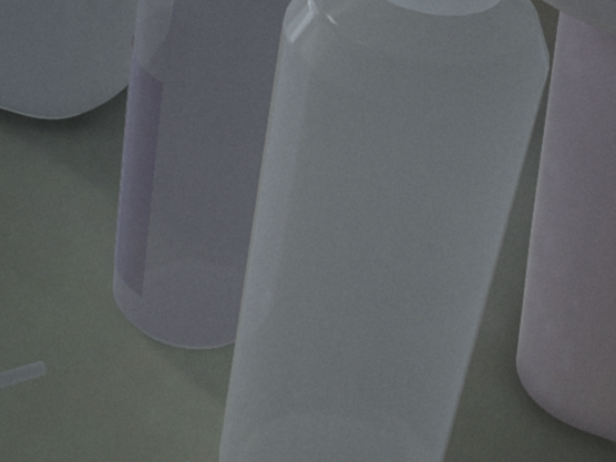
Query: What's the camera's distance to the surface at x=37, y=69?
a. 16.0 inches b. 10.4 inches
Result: a
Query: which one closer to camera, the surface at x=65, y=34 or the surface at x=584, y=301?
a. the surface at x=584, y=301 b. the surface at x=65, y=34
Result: a
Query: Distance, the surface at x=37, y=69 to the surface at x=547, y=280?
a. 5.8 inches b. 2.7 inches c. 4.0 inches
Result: a
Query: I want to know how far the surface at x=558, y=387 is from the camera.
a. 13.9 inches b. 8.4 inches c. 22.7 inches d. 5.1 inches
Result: a
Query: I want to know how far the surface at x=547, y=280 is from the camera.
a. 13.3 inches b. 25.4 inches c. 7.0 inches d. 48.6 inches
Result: a
